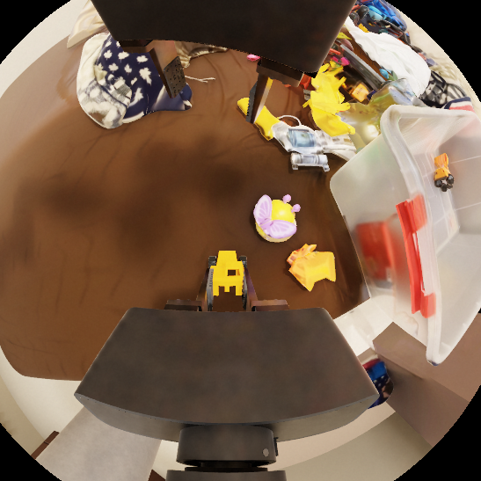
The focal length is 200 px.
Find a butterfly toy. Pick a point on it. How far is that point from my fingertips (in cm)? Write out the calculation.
Where the fingertips would meet: pixel (227, 278), depth ≈ 20.3 cm
Butterfly toy: pixel (278, 214), depth ≈ 24.2 cm
Ahead = object depth - fingertip depth = 24.2 - 20.3 = 3.9 cm
Right of the fingertips ≈ 6.4 cm
Down from the fingertips ≈ -7.2 cm
Straight-line distance = √(ahead² + right² + down²) = √(3.9² + 6.4² + (-7.2)²) = 10.4 cm
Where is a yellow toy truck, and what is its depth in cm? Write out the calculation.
Position in the image: (220, 271)
Opposite edges: (213, 273), (243, 273)
Size in the image = 243 - 213 = 30 px
Actual size ≈ 3.0 cm
Distance from the camera = focal length × actual size / size in the image = 200 × 3.0 / 30 = 20.0 cm
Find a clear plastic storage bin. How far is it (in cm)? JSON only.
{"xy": [416, 282], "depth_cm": 12.8}
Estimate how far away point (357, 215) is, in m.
0.231
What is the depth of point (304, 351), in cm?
8.6
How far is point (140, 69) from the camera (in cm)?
22.5
